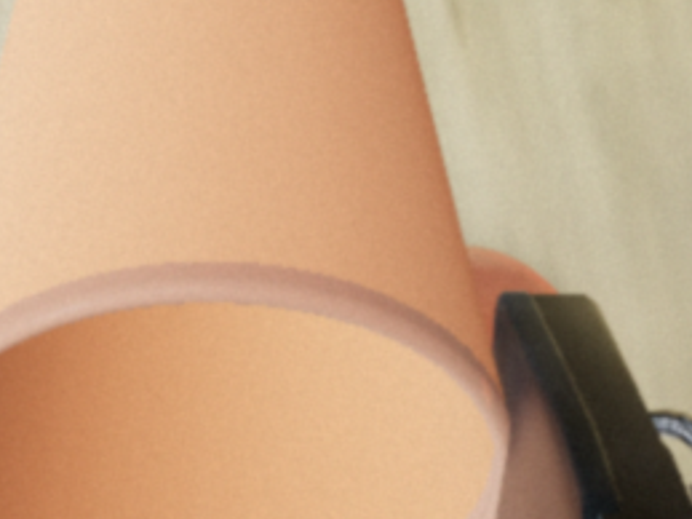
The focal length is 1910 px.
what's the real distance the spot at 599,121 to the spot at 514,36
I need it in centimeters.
2.3cm
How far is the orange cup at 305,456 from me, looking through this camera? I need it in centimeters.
Somewhere near 14.7cm.
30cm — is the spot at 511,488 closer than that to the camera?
Yep
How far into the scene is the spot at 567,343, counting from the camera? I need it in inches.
4.6in or so.
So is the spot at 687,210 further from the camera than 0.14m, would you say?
Yep
